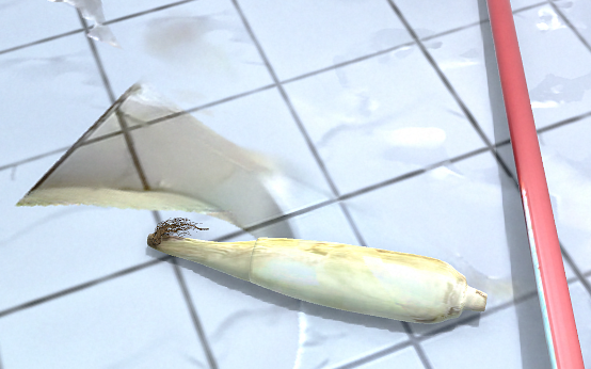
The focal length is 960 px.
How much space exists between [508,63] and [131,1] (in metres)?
0.396

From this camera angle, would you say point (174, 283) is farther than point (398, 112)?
No

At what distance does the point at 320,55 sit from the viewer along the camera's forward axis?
0.940m

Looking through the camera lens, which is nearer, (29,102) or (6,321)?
(6,321)

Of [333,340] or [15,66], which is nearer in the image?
[333,340]

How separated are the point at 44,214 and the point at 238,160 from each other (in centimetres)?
17.3

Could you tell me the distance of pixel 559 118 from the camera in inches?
34.54

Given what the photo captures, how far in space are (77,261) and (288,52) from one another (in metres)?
0.296

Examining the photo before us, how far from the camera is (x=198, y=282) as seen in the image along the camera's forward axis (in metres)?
0.785

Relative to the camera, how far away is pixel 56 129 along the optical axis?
0.893 meters

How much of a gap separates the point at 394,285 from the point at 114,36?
41.9 cm

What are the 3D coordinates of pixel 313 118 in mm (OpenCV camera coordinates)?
(16, -61, 889)

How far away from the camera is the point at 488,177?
839 mm

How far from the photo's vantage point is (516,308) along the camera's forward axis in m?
0.757

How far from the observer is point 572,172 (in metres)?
0.839

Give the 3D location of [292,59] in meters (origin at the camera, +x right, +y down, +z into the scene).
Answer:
(-0.003, -0.123, 0.938)

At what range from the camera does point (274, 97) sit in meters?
0.908

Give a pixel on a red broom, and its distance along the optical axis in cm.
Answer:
(537, 230), 72.8 cm
